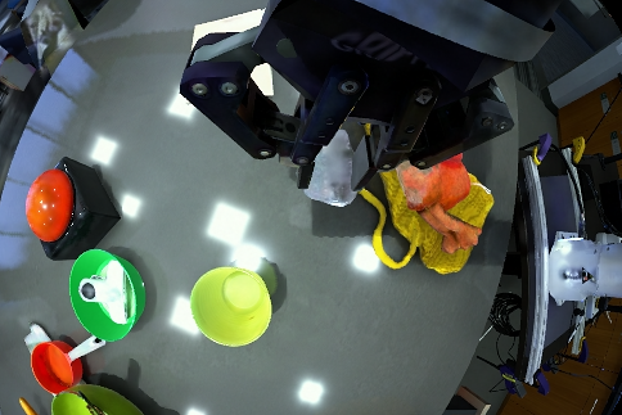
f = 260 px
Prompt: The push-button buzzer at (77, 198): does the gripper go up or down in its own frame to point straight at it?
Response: up

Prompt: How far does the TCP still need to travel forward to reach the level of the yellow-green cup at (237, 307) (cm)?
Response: 16.8 centimeters

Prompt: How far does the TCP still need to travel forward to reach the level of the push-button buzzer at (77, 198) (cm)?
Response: 7.6 centimeters

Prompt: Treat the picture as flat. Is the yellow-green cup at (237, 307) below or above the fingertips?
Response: below

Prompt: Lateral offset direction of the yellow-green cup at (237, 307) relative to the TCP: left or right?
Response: left

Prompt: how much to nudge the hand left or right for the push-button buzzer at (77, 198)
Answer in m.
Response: left: 0.277 meters

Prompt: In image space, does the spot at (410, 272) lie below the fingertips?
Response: yes

